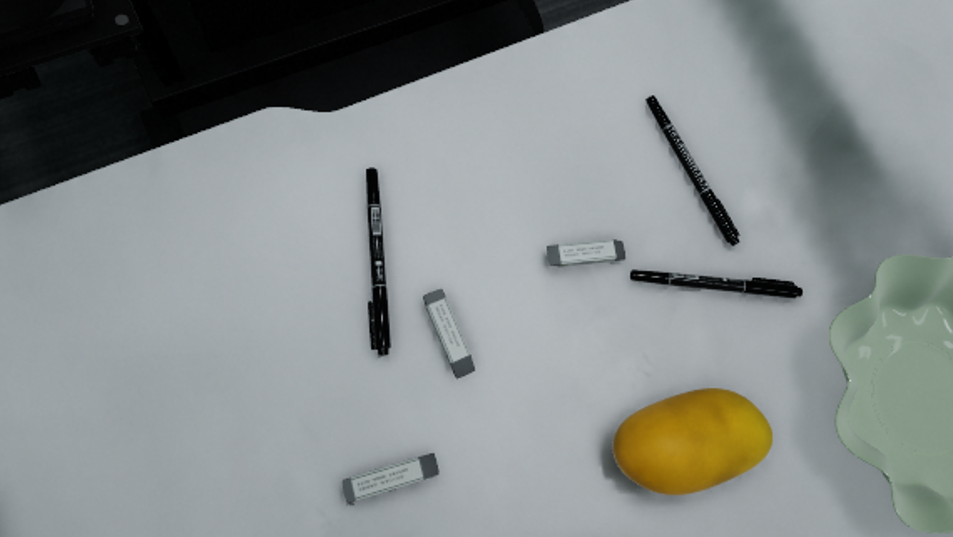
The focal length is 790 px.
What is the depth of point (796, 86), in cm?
70.4
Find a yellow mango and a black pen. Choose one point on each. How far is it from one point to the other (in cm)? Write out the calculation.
Yellow mango: pixel (687, 445), depth ≈ 54.2 cm
Black pen: pixel (373, 228), depth ≈ 58.9 cm
Difference across the image ≈ 26.9 cm
Depth difference = 58.9 - 54.2 = 4.7 cm
Straight-line distance = sqrt(difference across the image^2 + depth difference^2) = sqrt(26.9^2 + 4.7^2) = 27.3 cm
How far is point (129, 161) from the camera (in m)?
0.579
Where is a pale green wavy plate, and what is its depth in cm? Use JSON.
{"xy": [930, 335], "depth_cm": 65.5}
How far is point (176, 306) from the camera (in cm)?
55.8
